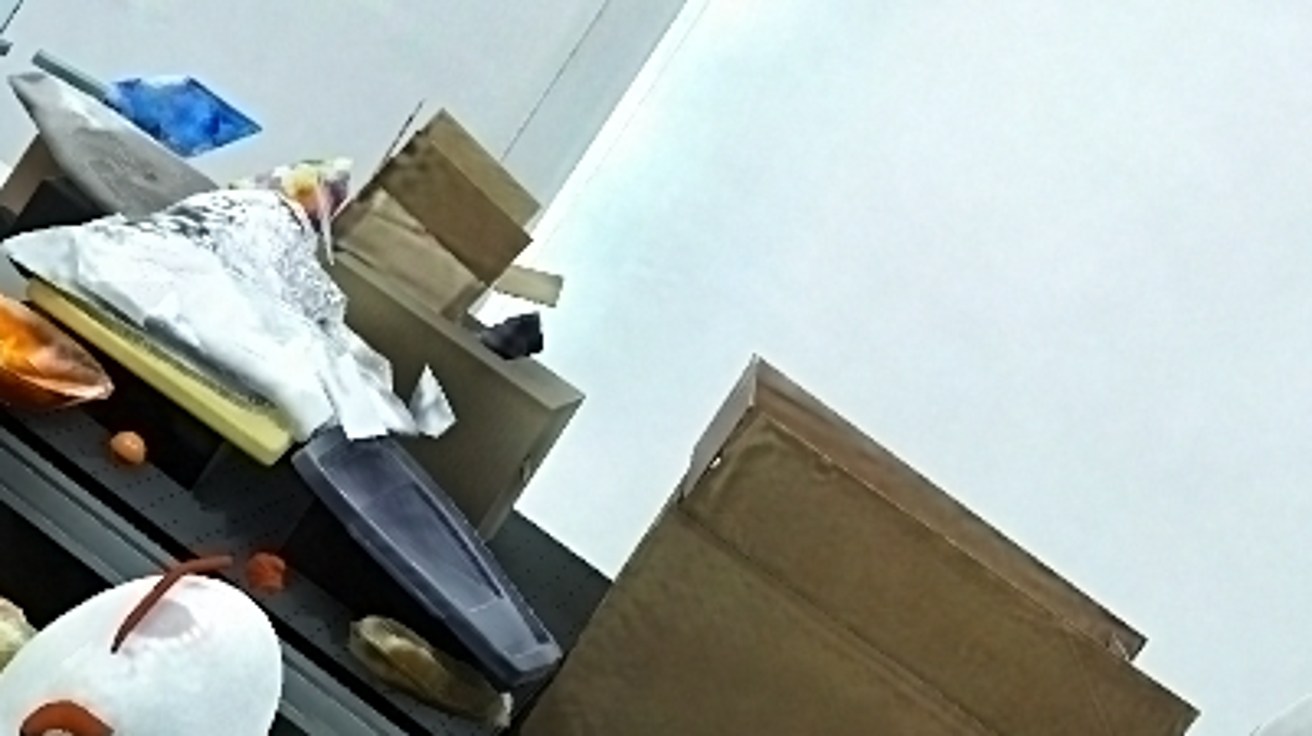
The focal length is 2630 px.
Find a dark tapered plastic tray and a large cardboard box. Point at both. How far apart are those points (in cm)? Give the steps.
Dark tapered plastic tray: at (368, 492), depth ≈ 233.9 cm
Large cardboard box: at (852, 580), depth ≈ 247.9 cm
Difference across the image ≈ 46.2 cm
Depth difference = 247.9 - 233.9 = 14.0 cm
Straight-line distance = sqrt(difference across the image^2 + depth difference^2) = sqrt(46.2^2 + 14.0^2) = 48.3 cm
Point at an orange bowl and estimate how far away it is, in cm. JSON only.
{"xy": [1, 332], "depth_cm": 231.5}
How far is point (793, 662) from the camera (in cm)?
249.3
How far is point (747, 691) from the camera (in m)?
2.50
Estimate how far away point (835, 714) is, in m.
2.49
